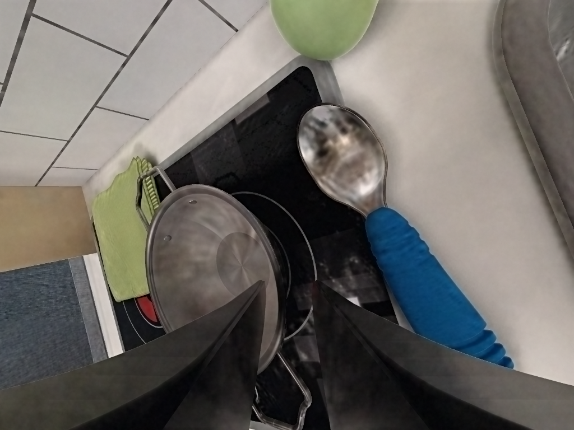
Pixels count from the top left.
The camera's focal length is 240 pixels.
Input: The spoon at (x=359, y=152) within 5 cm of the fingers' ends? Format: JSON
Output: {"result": false}
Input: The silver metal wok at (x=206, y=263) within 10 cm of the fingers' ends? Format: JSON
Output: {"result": true}
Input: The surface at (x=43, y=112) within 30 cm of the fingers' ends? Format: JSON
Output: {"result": true}
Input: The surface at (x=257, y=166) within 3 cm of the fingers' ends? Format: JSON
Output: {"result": false}
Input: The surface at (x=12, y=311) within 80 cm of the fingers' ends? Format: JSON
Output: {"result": true}
